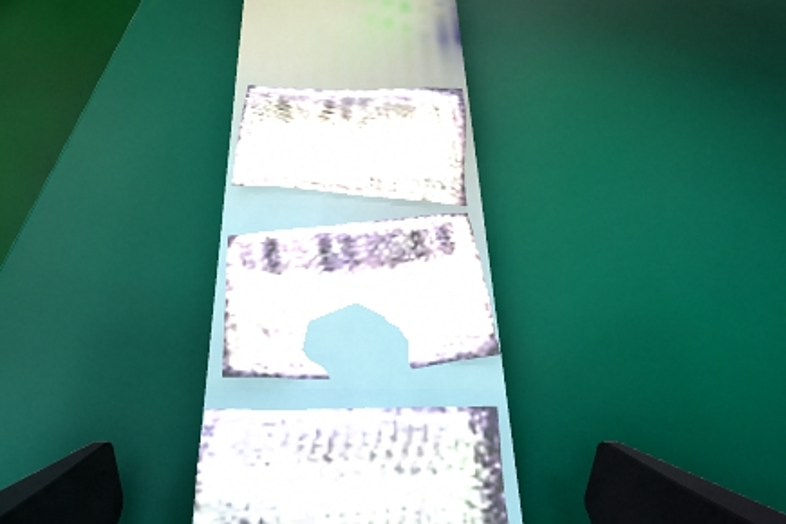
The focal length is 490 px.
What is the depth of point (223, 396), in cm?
10.1
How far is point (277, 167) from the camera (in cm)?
11.9
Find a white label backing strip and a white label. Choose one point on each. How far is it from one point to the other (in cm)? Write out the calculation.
White label backing strip: at (371, 365), depth ≈ 10.3 cm
White label: at (421, 523), depth ≈ 9.0 cm
Offset in the image plane ≈ 2.8 cm
Depth offset = 10.3 - 9.0 = 1.3 cm
Straight-line distance = √(offset in the image plane² + depth offset²) = √(2.8² + 1.3²) = 3.1 cm
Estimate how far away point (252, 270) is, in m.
0.11
